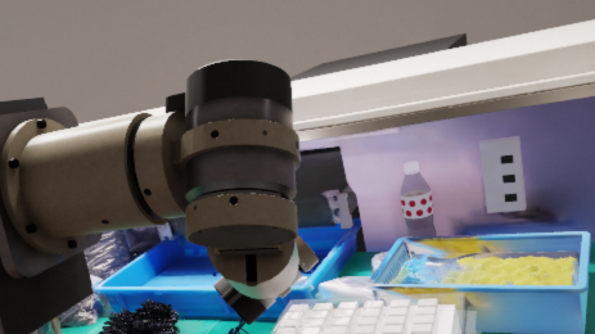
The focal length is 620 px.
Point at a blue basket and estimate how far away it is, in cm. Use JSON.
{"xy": [490, 267], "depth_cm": 106.6}
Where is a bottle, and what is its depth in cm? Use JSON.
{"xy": [418, 217], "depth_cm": 129.1}
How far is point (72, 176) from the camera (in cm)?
62.2
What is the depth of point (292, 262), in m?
0.691
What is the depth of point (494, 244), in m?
1.148
